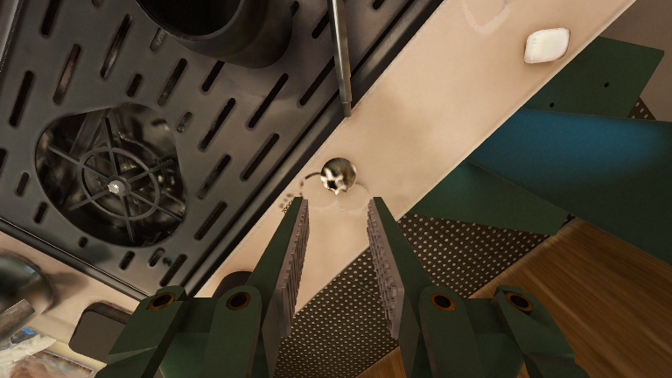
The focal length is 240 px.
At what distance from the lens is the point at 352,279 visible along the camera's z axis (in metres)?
1.26

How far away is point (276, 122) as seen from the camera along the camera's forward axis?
0.17 metres

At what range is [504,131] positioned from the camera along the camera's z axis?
20.53 inches

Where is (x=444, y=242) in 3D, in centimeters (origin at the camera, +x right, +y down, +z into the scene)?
(53.2, 26.3, 117.3)

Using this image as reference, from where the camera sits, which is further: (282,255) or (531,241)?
(531,241)

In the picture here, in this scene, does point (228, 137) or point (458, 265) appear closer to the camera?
point (228, 137)

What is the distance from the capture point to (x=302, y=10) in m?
0.14

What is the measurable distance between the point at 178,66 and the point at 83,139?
0.10 meters

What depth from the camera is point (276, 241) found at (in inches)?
3.74

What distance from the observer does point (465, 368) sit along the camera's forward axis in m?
0.05

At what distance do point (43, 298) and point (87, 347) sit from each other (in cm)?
6.6

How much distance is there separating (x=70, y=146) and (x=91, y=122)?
0.04 m

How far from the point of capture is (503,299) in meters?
0.06

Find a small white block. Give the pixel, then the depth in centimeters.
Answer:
(543, 44), 14.0 centimeters

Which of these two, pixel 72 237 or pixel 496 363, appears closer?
pixel 496 363

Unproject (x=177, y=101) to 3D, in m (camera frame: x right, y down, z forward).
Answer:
(-0.107, -0.059, 0.162)

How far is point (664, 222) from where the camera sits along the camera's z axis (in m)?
0.26

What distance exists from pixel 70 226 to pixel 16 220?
42 millimetres
